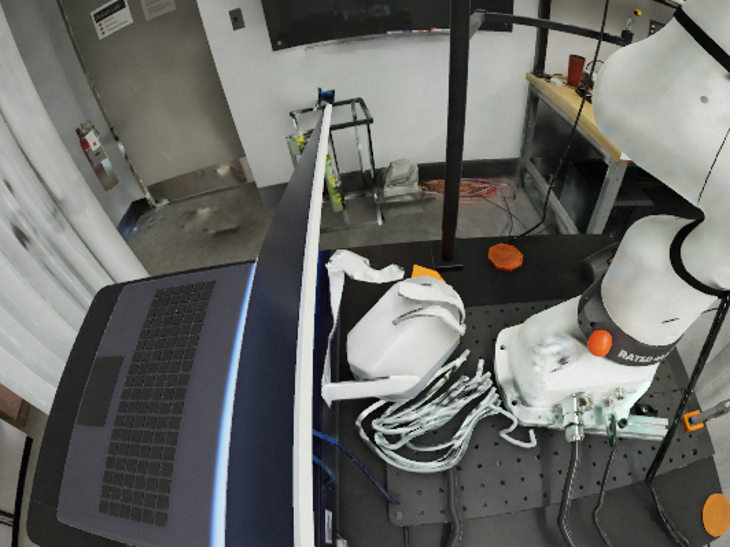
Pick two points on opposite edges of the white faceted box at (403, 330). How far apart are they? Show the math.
Actual size ≈ 16.7 cm
Edge pixels: (330, 328), (464, 332)
Size in the image = sqrt((464 - 330)^2 + (332 - 328)^2) = 134 px
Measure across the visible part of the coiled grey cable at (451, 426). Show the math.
Actual size ≈ 15.6 cm
Edge pixels: (388, 463), (498, 399)
Size in the image = sqrt((498 - 388)^2 + (463 - 399)^2) = 127 px
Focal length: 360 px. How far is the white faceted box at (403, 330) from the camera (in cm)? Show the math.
Depth = focal length * actual size / size in the image = 360 * 16.7 / 134 = 44.9 cm
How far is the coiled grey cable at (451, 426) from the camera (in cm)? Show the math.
Depth = focal length * actual size / size in the image = 360 * 15.6 / 127 = 44.2 cm
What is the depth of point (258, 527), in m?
0.162
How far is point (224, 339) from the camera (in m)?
0.425
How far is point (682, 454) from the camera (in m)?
0.375
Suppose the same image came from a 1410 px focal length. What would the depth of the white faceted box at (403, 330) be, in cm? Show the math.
Depth = focal length * actual size / size in the image = 1410 * 16.7 / 134 = 175.7 cm
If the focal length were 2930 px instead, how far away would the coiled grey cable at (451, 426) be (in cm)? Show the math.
Depth = focal length * actual size / size in the image = 2930 * 15.6 / 127 = 359.9 cm
